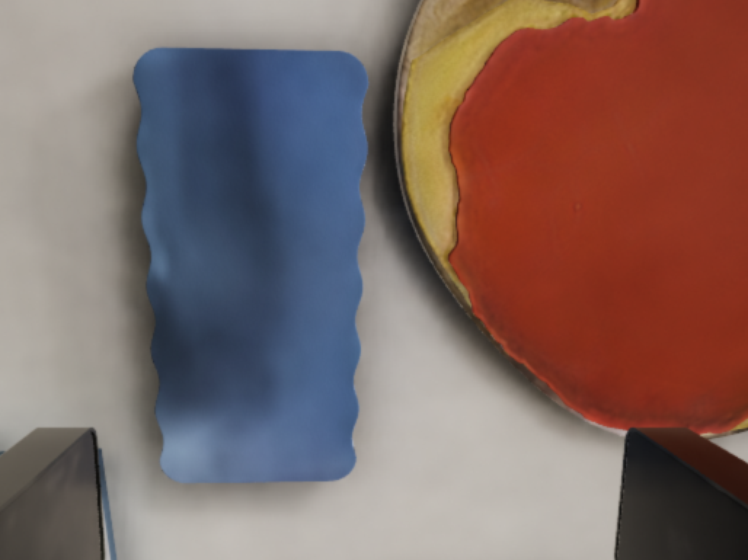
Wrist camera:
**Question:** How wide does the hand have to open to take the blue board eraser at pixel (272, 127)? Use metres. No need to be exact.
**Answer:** 0.05 m

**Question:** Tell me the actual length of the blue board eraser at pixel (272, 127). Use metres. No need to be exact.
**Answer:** 0.11 m

